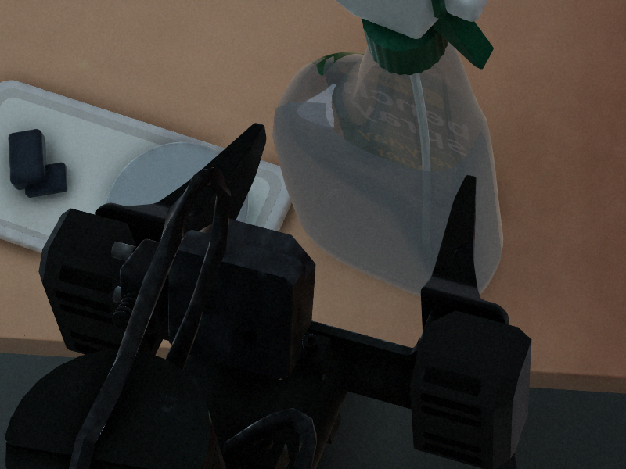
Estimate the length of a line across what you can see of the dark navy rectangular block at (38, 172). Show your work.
Real span ≈ 3.5 cm
Opposite edges: (31, 129), (42, 196)
Span in the image = √((42 − 31)² + (196 − 129)²) = 68 px
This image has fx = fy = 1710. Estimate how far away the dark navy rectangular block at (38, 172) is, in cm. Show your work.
Distance from the camera = focal length × real span / span in the image = 1710 × 3.5 / 68 = 88.0 cm
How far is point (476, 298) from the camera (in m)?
0.575
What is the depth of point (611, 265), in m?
0.843
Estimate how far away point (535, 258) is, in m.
0.849
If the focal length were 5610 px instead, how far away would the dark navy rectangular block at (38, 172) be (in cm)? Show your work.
Distance from the camera = focal length × real span / span in the image = 5610 × 3.5 / 68 = 288.8 cm
